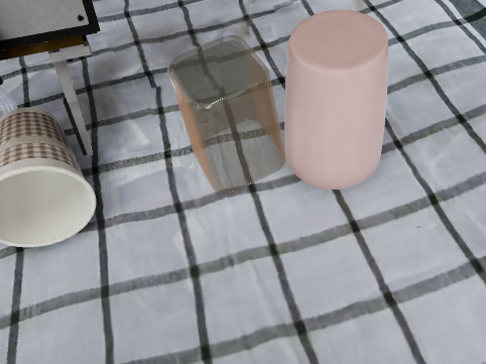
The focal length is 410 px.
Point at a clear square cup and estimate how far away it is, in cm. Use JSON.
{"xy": [203, 81], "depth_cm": 25.8}
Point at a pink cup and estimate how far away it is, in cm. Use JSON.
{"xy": [346, 79], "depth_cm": 23.1}
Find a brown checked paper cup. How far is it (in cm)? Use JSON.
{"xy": [36, 186], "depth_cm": 33.8}
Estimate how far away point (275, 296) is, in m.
0.269
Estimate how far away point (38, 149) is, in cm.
28.4
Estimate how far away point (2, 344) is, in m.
0.271
